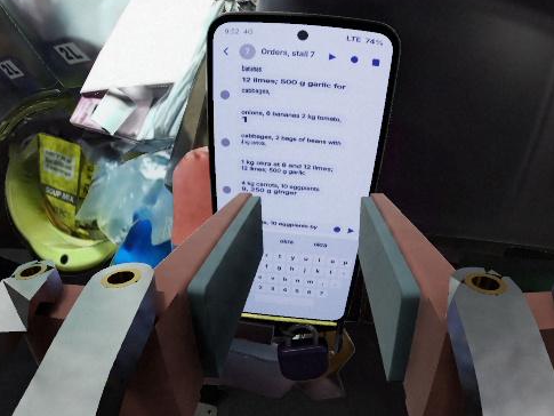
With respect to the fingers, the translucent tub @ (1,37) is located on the left.
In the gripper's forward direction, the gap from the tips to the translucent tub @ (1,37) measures 18.0 cm.
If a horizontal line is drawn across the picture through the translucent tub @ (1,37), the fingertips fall below it.
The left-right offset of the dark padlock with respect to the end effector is 0.8 cm to the left.
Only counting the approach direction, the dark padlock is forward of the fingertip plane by 6.7 cm.
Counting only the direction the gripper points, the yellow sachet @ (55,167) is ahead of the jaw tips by 25.7 cm.
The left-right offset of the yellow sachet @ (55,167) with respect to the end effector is 32.6 cm to the left.
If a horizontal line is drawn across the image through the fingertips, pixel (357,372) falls below it.
